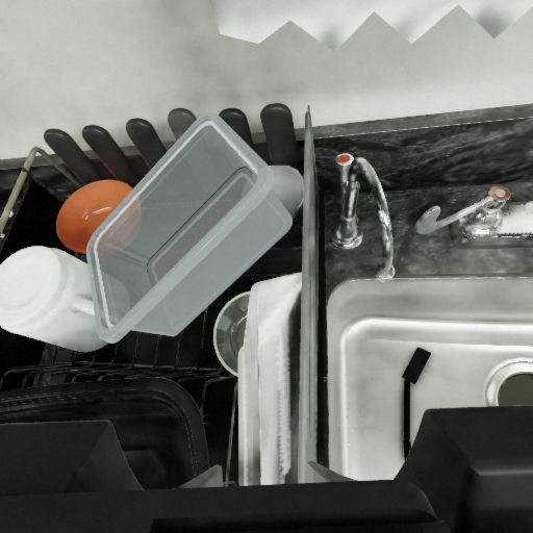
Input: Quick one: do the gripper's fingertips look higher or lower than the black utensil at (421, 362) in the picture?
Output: Lower.
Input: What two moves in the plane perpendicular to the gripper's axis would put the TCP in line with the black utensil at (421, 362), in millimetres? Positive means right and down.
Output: [228, 141]
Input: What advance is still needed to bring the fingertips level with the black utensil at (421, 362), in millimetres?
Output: 276
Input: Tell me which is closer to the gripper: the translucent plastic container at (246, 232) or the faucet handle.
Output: translucent plastic container
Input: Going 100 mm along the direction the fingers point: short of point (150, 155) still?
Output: Yes.
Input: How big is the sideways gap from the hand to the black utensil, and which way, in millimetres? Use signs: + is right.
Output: 228
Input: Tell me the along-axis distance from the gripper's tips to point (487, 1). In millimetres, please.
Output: 18
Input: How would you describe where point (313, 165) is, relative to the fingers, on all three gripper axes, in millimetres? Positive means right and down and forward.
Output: [57, -124, 233]
